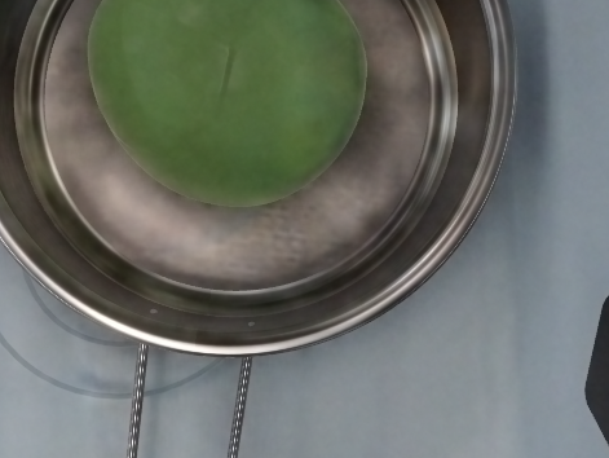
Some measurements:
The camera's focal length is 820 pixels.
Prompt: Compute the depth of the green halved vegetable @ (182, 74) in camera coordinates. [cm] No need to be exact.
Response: I'd estimate 14 cm.

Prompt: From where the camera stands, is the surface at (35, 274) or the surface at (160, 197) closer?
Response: Pretty sure it's the surface at (35, 274).

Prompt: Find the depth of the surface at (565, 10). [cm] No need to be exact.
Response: Approximately 14 cm.

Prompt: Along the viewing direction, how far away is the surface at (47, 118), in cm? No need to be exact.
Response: Approximately 17 cm.

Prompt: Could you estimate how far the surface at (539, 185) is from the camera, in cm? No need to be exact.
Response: It's 16 cm away.

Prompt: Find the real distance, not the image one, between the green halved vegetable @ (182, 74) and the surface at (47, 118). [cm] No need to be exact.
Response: About 5 cm.

